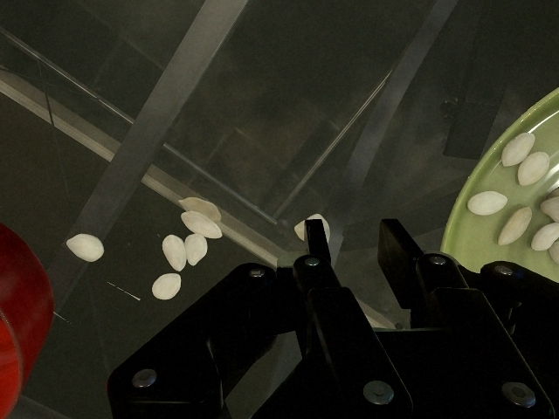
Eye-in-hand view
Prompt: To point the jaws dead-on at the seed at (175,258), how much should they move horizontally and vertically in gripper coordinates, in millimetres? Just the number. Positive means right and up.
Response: [-84, -19]

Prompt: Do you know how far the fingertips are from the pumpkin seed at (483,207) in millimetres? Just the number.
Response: 68

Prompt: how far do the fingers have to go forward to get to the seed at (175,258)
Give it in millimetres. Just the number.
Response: 17

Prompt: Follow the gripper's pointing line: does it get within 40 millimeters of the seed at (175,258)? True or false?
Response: False.

